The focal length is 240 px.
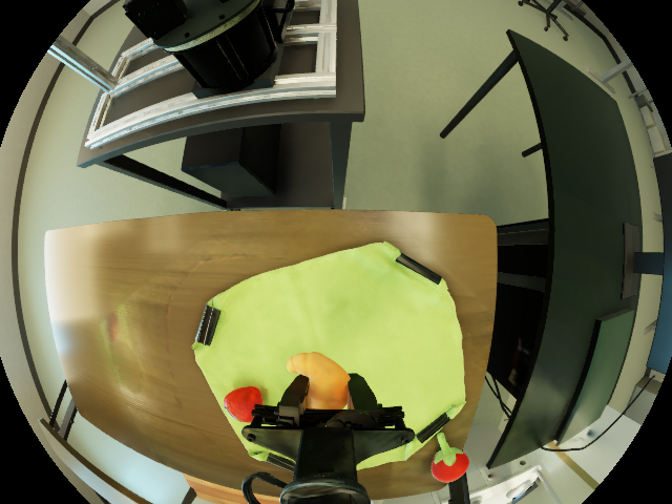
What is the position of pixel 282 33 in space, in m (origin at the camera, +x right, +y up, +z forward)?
(-0.054, 0.224, 0.172)

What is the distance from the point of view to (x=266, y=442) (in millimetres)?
108

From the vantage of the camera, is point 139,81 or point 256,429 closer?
point 256,429

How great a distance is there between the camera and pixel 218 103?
0.682 ft

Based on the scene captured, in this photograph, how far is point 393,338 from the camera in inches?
9.23

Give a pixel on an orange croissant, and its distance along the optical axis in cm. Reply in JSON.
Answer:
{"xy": [330, 386], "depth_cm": 15.0}

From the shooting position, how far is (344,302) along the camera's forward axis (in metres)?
0.234

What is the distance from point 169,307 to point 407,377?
0.288m

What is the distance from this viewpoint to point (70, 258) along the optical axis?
23.9 cm

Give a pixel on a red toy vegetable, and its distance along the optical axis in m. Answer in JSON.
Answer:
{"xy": [444, 468], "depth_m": 0.197}

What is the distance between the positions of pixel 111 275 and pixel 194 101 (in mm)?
260

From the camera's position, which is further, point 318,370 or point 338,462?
point 318,370

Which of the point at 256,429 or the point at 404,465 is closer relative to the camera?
the point at 256,429

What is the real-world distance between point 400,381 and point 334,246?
0.543 feet

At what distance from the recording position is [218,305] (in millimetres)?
231

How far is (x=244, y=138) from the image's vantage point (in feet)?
1.577

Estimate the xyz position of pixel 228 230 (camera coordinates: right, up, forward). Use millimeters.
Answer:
(-113, 23, 237)

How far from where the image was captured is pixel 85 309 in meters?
0.239

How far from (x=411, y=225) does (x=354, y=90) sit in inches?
6.08
